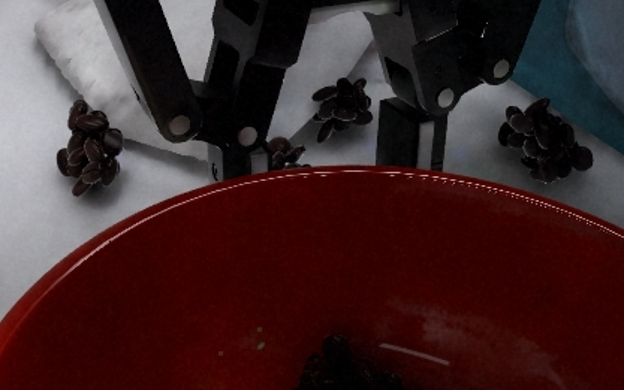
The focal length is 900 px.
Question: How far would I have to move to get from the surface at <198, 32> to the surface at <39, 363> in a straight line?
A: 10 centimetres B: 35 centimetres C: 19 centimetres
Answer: C

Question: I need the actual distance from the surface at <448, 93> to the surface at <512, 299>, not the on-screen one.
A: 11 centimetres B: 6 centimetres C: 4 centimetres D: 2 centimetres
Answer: B

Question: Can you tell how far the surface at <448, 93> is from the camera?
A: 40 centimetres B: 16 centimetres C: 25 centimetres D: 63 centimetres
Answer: C

